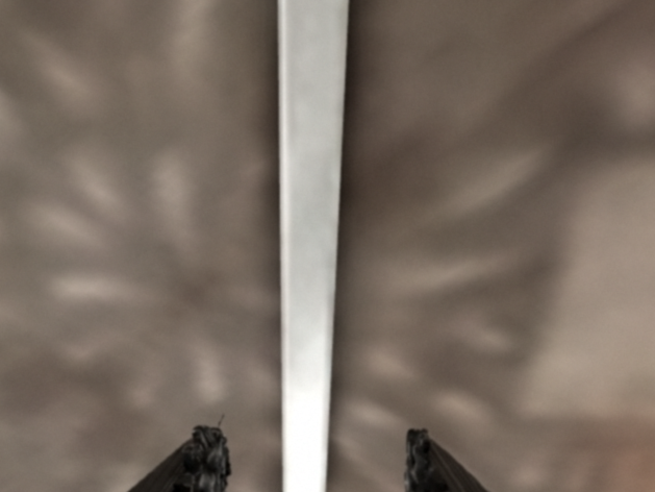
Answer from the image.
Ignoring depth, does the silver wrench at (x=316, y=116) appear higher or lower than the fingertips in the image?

higher

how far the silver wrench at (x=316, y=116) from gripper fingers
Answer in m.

0.061

